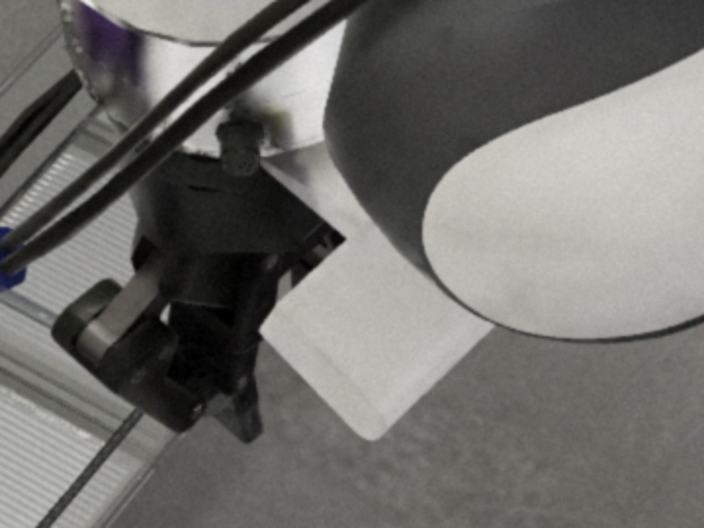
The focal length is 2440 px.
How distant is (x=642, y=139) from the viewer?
0.425 m

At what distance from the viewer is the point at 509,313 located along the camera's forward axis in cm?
46.6

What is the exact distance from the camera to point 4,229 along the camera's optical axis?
1.794ft

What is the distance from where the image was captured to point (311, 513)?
864mm

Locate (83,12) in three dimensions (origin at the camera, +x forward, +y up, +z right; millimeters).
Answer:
(559, 58, -62)

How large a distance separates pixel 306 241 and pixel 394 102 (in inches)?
7.60

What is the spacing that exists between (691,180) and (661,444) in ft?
1.538

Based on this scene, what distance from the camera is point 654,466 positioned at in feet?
2.896

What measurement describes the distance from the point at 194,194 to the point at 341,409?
7.5 centimetres

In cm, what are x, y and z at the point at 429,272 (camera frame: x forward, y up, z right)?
(46.2, -0.2, 1.5)

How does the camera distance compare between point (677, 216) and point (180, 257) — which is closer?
point (677, 216)

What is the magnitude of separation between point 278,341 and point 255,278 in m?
0.097

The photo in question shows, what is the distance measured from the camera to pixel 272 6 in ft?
1.469

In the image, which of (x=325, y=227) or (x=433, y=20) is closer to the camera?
(x=433, y=20)

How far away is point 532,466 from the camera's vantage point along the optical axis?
0.880 metres

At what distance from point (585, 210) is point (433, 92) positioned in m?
0.034

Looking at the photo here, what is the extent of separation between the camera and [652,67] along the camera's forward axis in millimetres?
414

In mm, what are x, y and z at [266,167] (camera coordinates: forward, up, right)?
(595, 24, -21)

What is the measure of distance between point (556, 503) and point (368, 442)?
7.1cm

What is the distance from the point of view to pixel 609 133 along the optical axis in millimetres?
425
